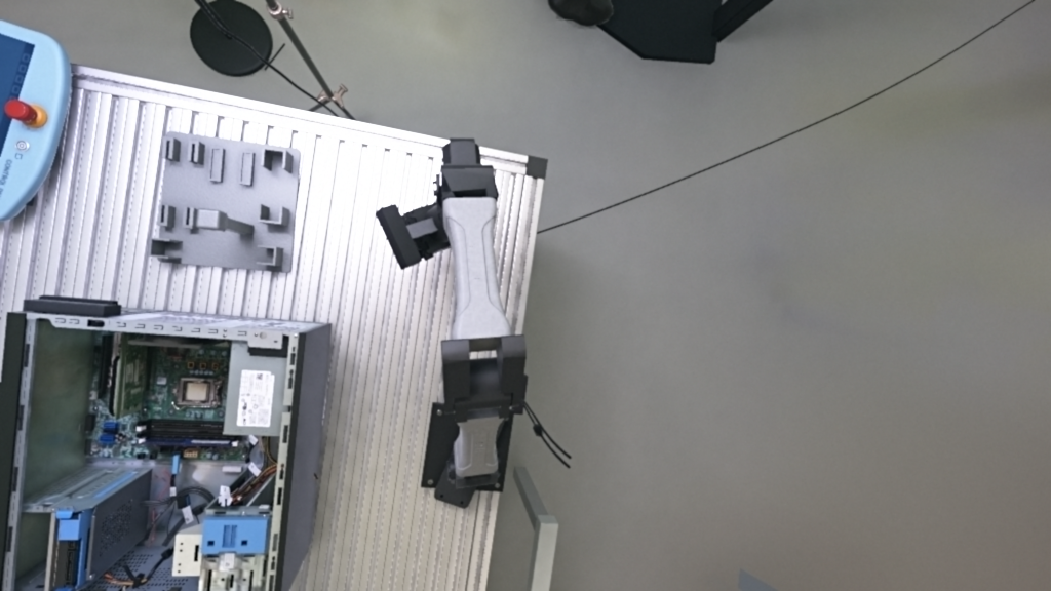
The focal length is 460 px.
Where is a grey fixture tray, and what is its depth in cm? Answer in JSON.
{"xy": [197, 223], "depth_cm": 65.7}
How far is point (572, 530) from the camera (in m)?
1.801
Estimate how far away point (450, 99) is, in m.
1.660
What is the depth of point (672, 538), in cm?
188.6
